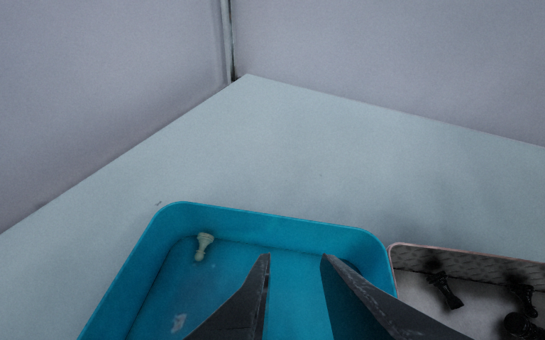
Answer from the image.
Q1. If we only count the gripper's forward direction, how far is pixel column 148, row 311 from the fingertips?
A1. 19mm

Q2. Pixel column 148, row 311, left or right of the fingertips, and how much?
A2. left by 110mm

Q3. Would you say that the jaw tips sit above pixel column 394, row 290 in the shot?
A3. yes

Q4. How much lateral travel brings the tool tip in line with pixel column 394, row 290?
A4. right by 69mm

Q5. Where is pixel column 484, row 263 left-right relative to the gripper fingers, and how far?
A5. right by 167mm

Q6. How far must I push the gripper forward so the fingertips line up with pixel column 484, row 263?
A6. 47mm

